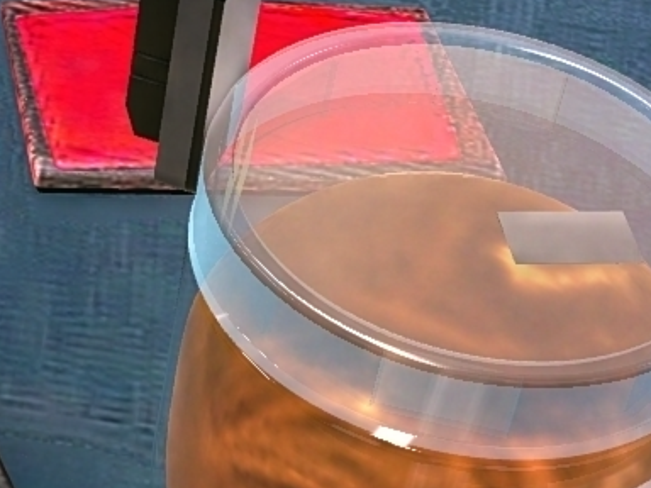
- range to the spot at pixel <646, 66>: 29.3 in
- foreground pick, the spot at pixel <161, 363> vs the spot at pixel <168, 72>: the spot at pixel <168, 72>
- the spot at pixel <22, 387> distance to camera: 23.6 in
- the spot at pixel <38, 82> distance from viewpoint: 26.8 in
